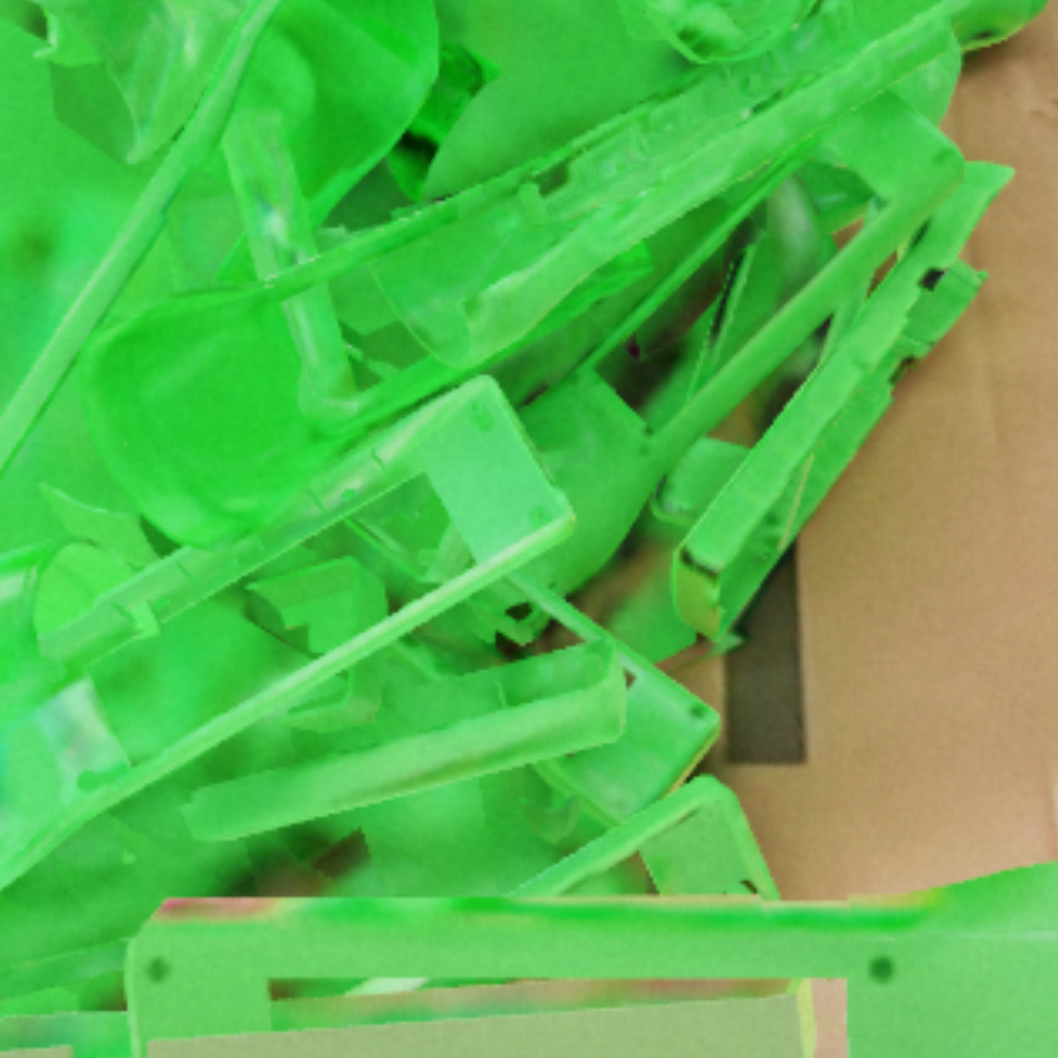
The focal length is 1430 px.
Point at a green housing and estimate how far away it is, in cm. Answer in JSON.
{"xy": [704, 580], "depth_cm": 38.6}
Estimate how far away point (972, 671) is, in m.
0.404
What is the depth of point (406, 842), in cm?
35.7
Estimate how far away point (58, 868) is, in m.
0.339
